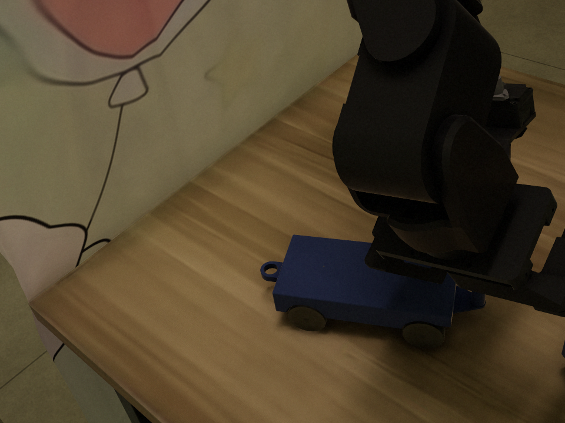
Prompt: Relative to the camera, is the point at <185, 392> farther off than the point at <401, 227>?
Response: yes

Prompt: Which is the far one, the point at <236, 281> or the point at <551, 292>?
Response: the point at <236, 281>

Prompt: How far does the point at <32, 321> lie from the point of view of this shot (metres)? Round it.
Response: 1.65 m

